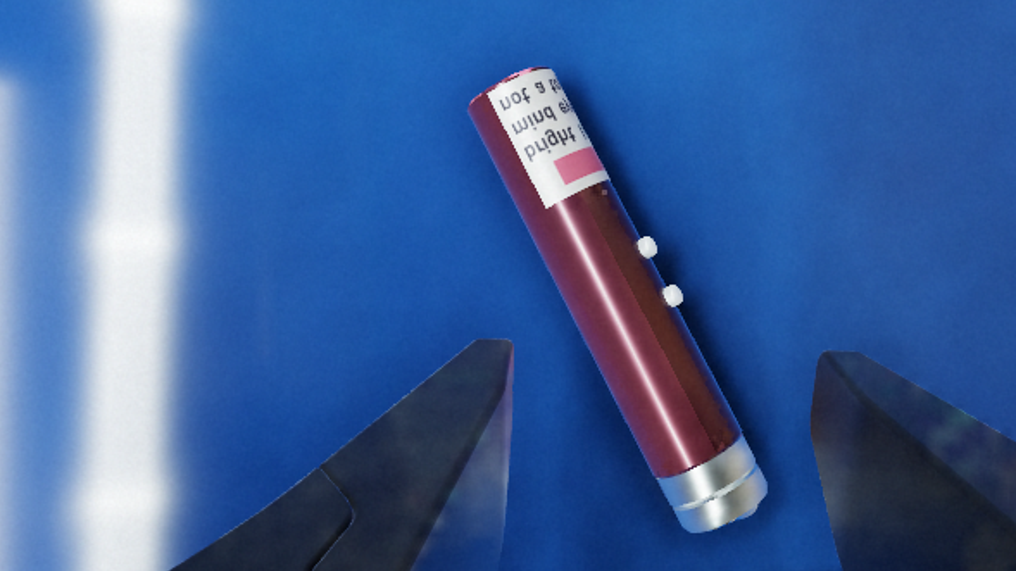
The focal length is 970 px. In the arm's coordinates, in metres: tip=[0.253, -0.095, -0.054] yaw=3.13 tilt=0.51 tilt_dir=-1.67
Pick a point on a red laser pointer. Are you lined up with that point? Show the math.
Red laser pointer: at (568, 218)
Where the gripper would land: (646, 385)
Gap right in the image: about -0.010 m
Gap up in the image: about 0.020 m
Image right, in the arm's axes = (cos(yaw), sin(yaw)) = (cos(3.13), sin(3.13)) = (-1.000, 0.012)
Image up, in the arm's axes = (-sin(yaw), cos(yaw)) = (-0.012, -1.000)
Move = gap right * image right + gap up * image up = -0.010 * (-1.000, 0.012) + 0.020 * (-0.012, -1.000) = (0.010, -0.020) m
New position = tip + move = (0.253, -0.095) + (0.010, -0.020) = (0.263, -0.115) m
Length of the move = sqrt(0.010^2 + (-0.020)^2) = 0.022 m
Lined up (within 0.02 m)? 0.022 >= 0.02, so no
